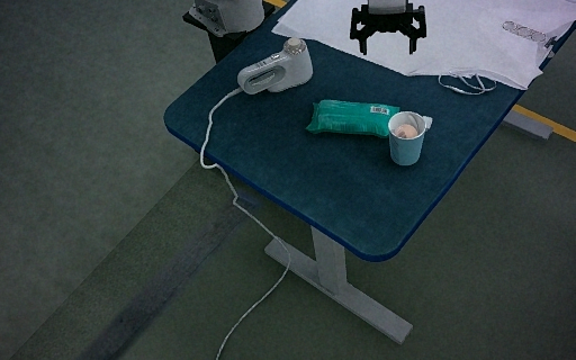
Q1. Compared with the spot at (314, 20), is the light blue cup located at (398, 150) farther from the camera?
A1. No

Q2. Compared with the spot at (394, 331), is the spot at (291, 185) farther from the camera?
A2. No

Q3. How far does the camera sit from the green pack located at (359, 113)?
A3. The camera is 1.35m from the green pack located at (359, 113).

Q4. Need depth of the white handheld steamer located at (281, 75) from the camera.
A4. 1.45m from the camera.

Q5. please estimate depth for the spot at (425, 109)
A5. About 1.39m.

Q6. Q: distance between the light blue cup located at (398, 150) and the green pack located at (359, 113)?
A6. About 0.15m.

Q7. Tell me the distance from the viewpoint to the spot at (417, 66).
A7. The camera is 1.47m from the spot at (417, 66).

